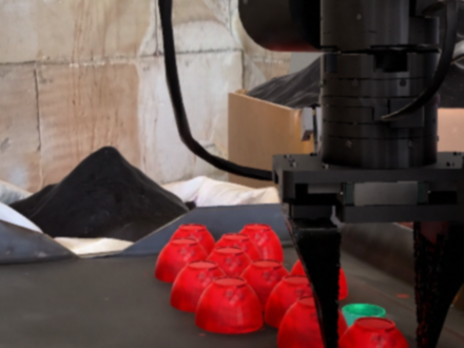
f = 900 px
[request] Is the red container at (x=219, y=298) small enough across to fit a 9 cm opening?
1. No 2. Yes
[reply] 2.
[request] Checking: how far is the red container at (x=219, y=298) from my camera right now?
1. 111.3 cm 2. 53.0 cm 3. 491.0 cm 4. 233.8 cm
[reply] 2.
